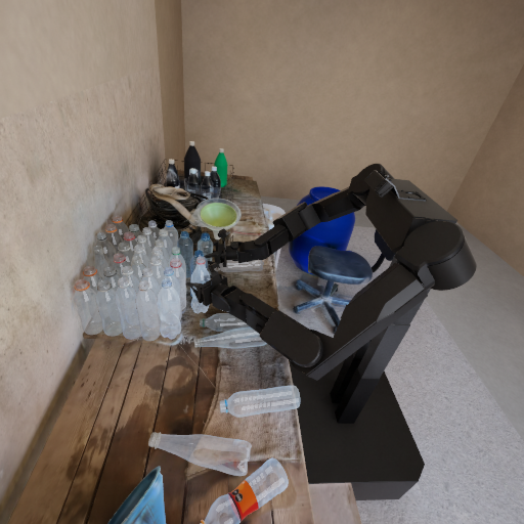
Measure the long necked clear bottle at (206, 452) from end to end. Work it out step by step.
True span ≈ 23.6 cm
Edge pixels: (148, 443), (249, 459)
Span in pixels = √((249 − 148)² + (459 − 443)²) = 102 px
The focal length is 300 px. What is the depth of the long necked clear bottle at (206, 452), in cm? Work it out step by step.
Distance from the camera = focal length × true span / span in pixels = 300 × 23.6 / 102 = 69.4 cm
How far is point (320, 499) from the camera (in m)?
0.680
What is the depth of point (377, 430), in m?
1.376
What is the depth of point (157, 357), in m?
0.927
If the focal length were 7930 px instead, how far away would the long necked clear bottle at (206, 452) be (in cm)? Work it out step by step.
Distance from the camera = focal length × true span / span in pixels = 7930 × 23.6 / 102 = 1834.8 cm
